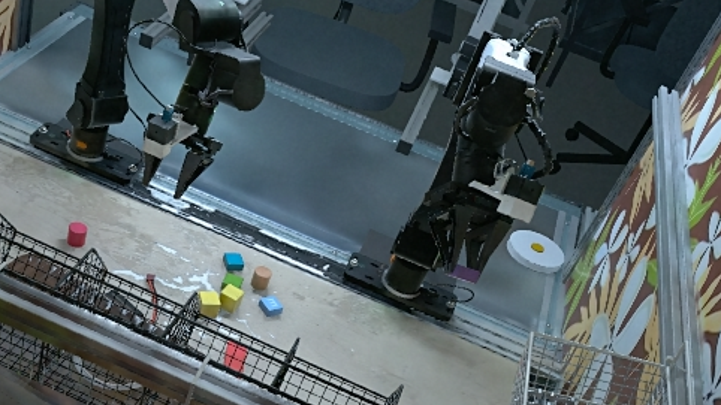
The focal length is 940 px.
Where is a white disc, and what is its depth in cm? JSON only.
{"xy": [536, 247], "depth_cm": 182.5}
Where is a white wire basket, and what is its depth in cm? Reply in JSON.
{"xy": [522, 375], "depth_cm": 99.3}
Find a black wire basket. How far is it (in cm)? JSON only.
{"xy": [142, 399], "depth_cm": 88.8}
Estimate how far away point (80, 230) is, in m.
1.497
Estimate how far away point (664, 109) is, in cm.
147.4
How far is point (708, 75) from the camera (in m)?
1.419
